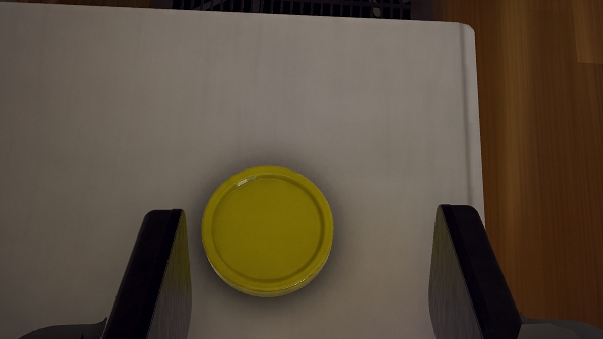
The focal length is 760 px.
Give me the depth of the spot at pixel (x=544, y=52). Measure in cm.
About 94.8 cm

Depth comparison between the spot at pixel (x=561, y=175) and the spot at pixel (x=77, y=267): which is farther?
The spot at pixel (x=561, y=175)

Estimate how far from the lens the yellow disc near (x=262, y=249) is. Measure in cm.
About 18.2 cm

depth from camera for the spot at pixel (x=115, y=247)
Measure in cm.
About 18.8 cm

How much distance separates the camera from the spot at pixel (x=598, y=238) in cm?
About 85.9 cm

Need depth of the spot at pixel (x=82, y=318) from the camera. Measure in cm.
About 18.1 cm

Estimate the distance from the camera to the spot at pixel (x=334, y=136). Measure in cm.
About 20.0 cm

